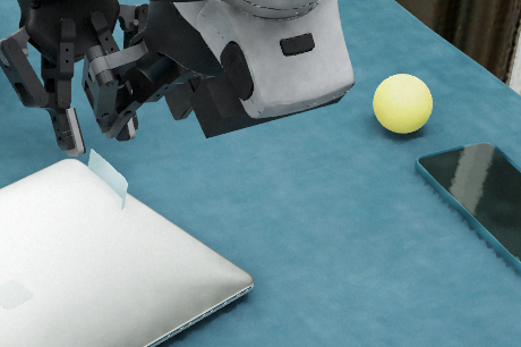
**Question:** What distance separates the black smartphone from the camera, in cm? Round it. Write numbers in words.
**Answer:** One hundred thirty-six centimetres.

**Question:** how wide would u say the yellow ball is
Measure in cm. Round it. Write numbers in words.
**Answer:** Five centimetres.

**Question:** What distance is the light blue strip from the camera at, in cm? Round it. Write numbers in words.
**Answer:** One hundred twenty-nine centimetres.

